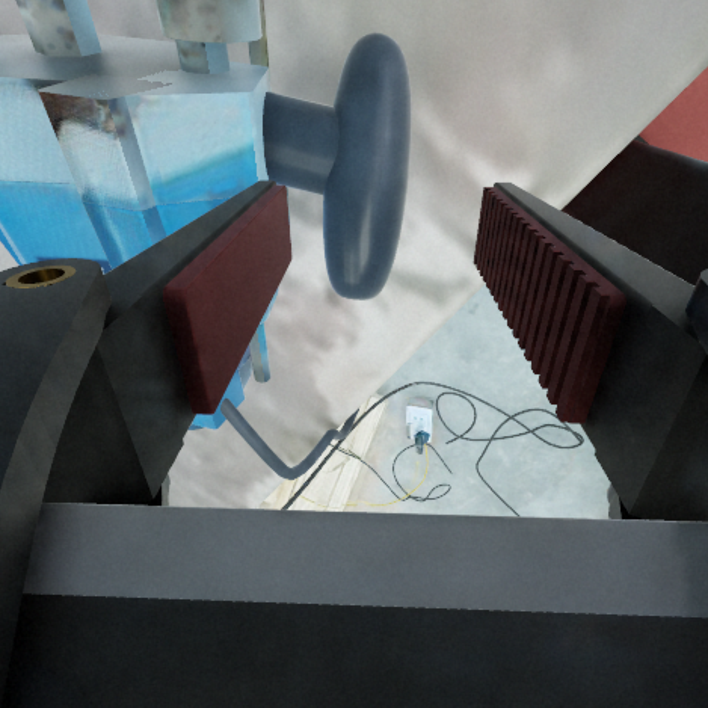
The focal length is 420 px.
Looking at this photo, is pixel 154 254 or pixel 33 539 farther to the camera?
pixel 154 254

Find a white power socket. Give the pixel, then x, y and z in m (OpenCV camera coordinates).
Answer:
(423, 406), at (0.201, 0.143, 1.219)

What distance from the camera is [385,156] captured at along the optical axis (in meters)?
0.149

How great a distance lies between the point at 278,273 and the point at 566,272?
0.223 ft

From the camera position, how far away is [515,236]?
0.278 feet

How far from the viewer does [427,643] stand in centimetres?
1.9

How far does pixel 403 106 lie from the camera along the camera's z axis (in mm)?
152

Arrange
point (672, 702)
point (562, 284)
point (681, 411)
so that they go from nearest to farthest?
point (672, 702), point (681, 411), point (562, 284)

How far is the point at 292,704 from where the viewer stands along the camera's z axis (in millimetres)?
18

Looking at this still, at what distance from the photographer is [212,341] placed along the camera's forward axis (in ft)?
0.210

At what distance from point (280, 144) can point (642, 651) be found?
16.9 centimetres

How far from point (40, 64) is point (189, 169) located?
70 millimetres

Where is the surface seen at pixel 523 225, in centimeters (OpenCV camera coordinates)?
(3.3, -2.5, 8.0)

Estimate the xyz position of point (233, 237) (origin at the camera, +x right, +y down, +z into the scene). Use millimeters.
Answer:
(-21, -21, 72)

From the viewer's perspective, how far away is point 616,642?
0.019 m

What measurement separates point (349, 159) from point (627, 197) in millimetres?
596

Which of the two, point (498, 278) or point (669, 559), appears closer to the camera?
point (669, 559)

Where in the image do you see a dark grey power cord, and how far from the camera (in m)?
(261,447), 0.251 m

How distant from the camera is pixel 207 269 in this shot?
0.201 feet
